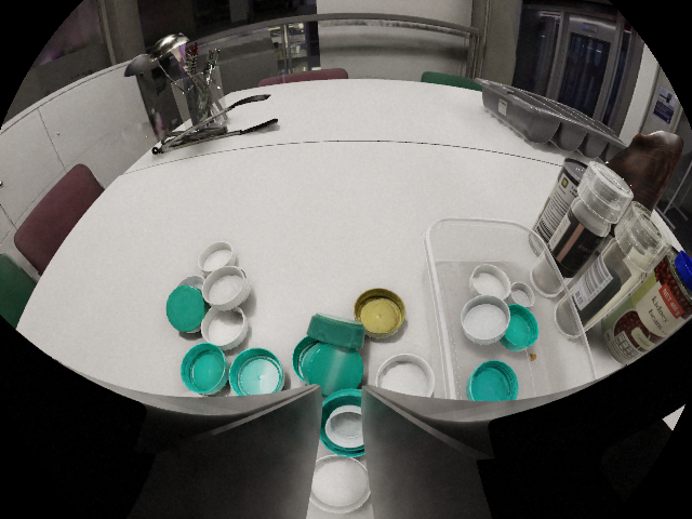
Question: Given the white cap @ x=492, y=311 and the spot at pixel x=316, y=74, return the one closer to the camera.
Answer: white cap @ x=492, y=311

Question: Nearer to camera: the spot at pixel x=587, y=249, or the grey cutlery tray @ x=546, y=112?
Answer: spot at pixel x=587, y=249

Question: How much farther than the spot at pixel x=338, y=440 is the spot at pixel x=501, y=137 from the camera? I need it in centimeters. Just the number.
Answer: 34.4

